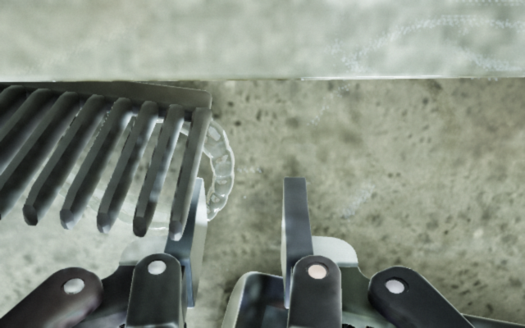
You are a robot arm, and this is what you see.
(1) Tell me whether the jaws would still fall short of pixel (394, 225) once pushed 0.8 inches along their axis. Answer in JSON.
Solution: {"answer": false}
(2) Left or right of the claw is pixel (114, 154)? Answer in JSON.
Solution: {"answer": "left"}
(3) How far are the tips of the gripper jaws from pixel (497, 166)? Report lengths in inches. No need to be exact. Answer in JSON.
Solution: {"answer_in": 4}
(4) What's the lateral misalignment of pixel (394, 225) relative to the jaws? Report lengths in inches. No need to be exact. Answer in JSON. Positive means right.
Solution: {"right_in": 2}
